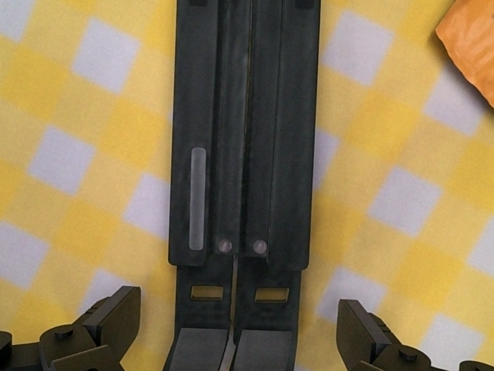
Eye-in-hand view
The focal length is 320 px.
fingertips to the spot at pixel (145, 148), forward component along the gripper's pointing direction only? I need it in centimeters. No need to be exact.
around 2 cm

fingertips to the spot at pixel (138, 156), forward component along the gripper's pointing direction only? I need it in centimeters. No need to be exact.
around 2 cm

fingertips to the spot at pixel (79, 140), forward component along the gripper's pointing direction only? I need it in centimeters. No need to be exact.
around 2 cm

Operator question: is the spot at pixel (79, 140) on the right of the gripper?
no

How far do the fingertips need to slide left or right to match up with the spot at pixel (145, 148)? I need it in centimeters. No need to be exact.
left by 5 cm

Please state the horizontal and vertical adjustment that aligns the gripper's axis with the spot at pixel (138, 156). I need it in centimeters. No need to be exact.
left by 5 cm, then up by 7 cm

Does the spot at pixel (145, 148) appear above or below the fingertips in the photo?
above

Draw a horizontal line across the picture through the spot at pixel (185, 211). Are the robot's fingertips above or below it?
below

